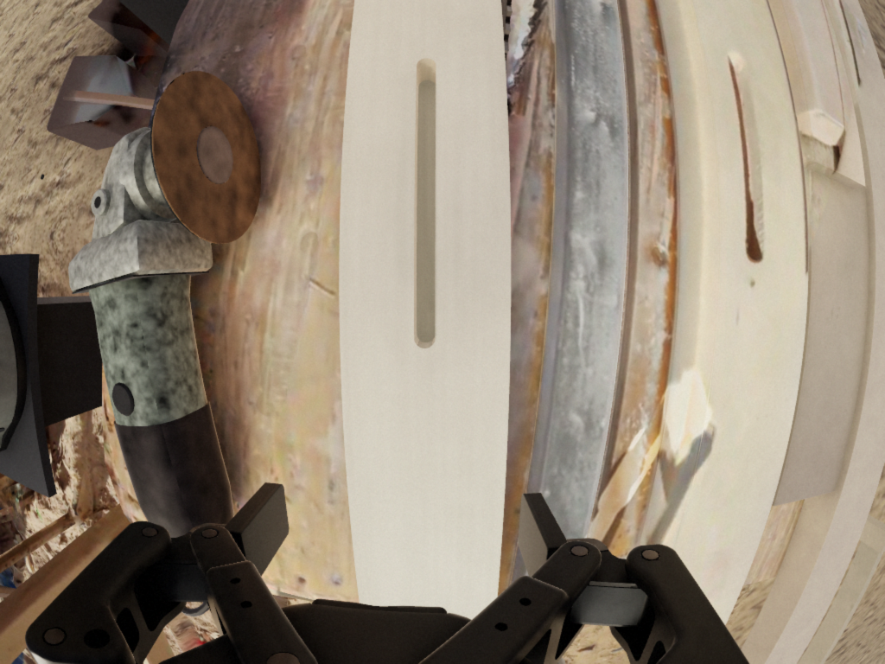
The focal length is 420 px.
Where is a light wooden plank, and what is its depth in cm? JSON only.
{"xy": [417, 317], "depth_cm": 22.5}
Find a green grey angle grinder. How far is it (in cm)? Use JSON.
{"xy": [206, 134], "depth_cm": 18.1}
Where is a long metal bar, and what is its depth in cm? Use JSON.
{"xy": [579, 155], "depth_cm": 23.6}
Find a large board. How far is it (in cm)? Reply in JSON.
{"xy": [760, 164], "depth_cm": 19.6}
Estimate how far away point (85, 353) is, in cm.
37.2
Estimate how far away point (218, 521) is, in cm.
22.3
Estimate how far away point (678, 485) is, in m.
0.23
